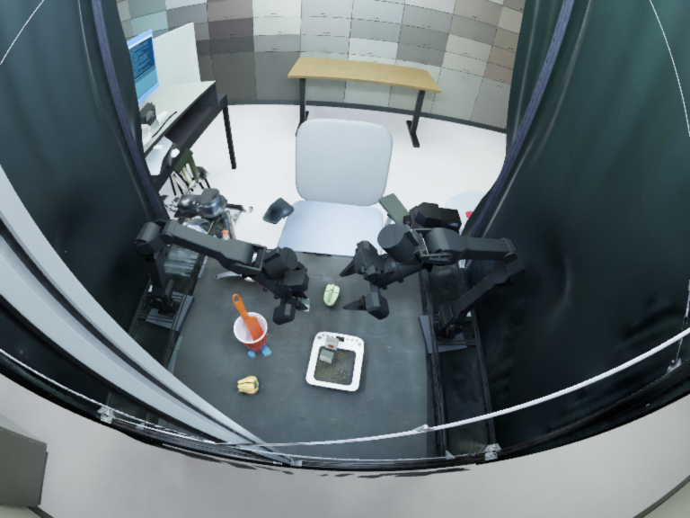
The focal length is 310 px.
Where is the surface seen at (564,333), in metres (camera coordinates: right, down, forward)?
(0.496, 0.168, 0.570)

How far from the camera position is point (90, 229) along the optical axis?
74.1 centimetres

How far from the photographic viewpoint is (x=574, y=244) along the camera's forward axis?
1.892 feet

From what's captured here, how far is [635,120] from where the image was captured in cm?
36.9

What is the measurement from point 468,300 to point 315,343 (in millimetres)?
466

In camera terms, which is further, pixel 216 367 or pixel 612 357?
pixel 216 367

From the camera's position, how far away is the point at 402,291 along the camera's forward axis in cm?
110.4

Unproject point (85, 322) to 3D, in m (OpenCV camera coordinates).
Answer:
(-0.082, 0.020, 0.074)

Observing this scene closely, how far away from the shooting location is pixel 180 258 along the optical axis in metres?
1.12

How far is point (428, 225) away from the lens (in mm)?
1275

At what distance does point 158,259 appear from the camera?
0.74 m

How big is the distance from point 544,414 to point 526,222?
519mm

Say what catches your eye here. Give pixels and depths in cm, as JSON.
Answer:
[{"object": "white tray", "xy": [333, 376], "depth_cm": 85.6}, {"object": "orange utensil", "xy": [258, 330], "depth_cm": 90.0}]

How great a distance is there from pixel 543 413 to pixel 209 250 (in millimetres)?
888

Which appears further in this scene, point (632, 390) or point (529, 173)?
point (529, 173)

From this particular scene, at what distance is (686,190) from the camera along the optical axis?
0.869 feet

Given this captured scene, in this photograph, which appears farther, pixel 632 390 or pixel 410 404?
pixel 410 404

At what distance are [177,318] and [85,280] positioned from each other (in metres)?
0.34
